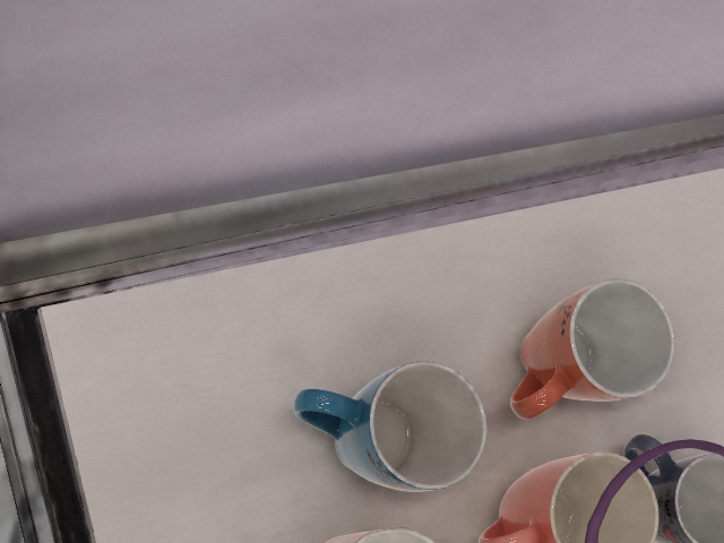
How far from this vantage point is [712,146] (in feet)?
4.316

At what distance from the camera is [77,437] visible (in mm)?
1076

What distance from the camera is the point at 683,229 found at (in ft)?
4.180

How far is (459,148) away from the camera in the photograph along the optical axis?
1216 mm

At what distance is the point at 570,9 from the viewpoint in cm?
84.9

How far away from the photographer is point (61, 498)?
3.535 ft

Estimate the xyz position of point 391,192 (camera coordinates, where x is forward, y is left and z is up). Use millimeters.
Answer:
(1250, -23, 60)

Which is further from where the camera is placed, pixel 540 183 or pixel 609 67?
pixel 540 183

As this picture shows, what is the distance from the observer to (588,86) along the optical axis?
1.088 metres

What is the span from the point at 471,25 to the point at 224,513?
42.3 cm

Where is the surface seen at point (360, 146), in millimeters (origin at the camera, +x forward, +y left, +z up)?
(1102, 1, 84)

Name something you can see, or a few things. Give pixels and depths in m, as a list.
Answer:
- blue mug (403,449): 1.144 m
- orange mug (574,355): 1.102 m

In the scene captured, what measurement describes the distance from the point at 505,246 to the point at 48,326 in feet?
1.129

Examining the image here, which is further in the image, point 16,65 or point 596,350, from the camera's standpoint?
point 596,350

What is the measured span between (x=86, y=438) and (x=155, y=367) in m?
0.067

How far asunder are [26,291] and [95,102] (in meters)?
0.331

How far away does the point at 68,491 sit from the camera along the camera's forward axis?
108.0 centimetres

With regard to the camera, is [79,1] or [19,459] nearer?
[79,1]
